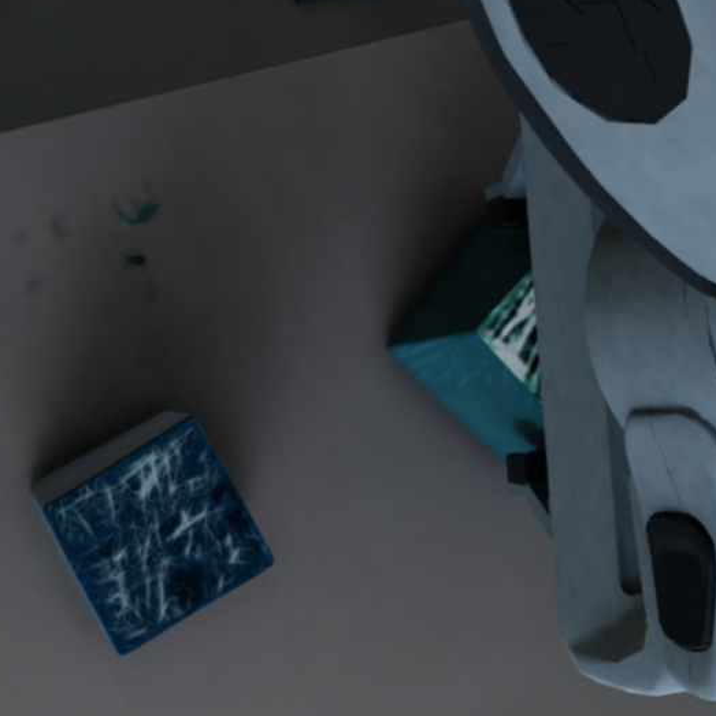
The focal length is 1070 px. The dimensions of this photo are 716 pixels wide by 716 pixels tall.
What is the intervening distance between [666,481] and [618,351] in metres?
0.030

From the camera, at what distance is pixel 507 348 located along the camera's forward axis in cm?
33.7

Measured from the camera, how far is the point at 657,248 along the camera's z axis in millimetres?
162

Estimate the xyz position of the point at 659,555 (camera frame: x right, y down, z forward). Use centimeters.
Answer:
(6.8, 4.5, 24.2)

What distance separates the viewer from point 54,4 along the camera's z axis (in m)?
1.103

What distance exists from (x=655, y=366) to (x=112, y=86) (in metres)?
0.992

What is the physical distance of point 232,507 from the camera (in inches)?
13.29

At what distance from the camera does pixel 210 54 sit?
45.38 inches

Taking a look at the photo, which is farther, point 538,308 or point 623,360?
point 538,308

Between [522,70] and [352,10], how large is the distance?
1.106m

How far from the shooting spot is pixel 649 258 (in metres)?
0.222

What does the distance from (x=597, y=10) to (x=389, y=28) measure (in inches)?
44.61

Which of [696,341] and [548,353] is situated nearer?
[696,341]

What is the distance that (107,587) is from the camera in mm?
325

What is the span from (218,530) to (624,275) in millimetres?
163

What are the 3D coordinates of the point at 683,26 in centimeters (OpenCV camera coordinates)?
(3.9, -3.9, 12.6)

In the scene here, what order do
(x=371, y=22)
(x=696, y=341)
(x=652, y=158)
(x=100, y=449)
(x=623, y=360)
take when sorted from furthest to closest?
(x=371, y=22), (x=100, y=449), (x=623, y=360), (x=696, y=341), (x=652, y=158)

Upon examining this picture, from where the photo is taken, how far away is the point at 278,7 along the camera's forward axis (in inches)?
46.41

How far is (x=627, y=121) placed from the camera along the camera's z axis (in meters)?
0.146

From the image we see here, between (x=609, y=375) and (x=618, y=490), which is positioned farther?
(x=618, y=490)

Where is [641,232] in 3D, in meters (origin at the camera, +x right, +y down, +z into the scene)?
(0.043, -0.019, 0.162)

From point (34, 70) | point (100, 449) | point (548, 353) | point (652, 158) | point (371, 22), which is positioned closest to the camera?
point (652, 158)
